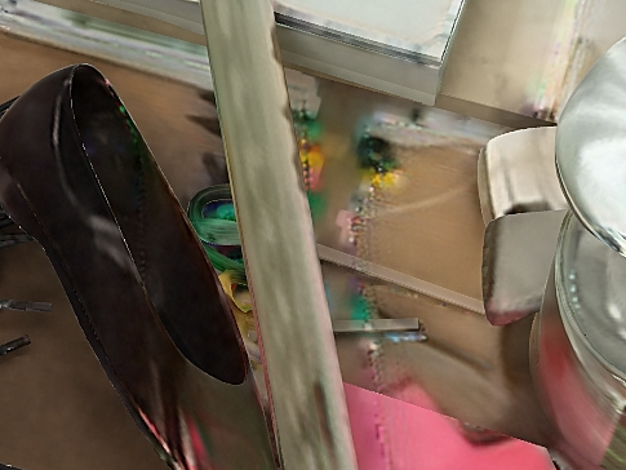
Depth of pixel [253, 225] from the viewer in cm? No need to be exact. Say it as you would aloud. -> One hundred fifty-seven centimetres
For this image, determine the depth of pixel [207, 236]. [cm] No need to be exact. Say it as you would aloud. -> One hundred sixty-three centimetres
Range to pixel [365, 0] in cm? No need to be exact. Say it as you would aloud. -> One hundred sixty-one centimetres
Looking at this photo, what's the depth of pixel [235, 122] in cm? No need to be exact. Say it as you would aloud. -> One hundred fifty-eight centimetres
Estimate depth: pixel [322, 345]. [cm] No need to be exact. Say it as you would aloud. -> One hundred fifty-five centimetres
